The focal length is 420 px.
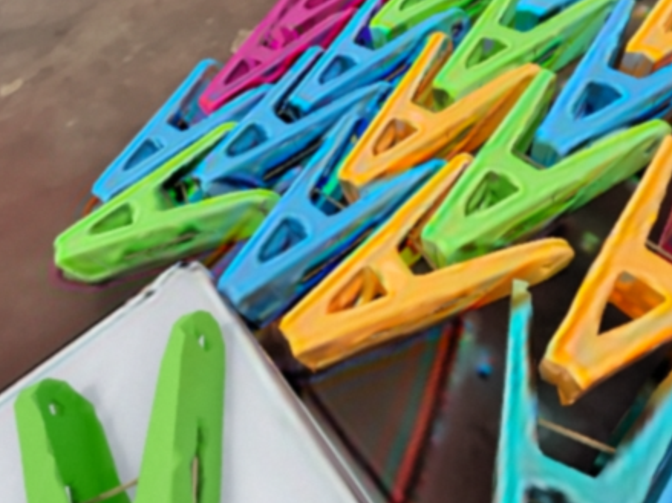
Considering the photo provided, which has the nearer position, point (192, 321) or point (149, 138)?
point (192, 321)

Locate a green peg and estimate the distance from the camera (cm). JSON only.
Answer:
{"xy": [490, 181], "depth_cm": 8.6}

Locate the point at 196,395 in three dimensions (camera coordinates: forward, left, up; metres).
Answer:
(0.069, 0.021, -0.023)

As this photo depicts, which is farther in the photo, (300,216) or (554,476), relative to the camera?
(300,216)

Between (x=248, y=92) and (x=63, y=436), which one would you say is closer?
(x=63, y=436)

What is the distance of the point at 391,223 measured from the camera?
85 millimetres

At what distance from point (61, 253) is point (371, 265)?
0.08 m

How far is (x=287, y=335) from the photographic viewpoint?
8.0 cm

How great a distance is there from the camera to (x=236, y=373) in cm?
7.9

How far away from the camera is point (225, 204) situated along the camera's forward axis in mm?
101

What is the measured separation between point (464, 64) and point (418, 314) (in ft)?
0.21

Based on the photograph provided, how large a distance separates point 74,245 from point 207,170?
3.6cm

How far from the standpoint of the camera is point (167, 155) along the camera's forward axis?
11.6 cm

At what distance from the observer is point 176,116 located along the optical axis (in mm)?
131

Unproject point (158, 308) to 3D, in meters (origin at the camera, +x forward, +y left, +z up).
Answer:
(0.091, 0.035, -0.012)

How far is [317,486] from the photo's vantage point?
0.07 metres

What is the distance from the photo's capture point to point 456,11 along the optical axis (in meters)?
0.11

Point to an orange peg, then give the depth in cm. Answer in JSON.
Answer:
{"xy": [404, 308], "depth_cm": 7.5}

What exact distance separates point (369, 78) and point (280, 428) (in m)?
0.09
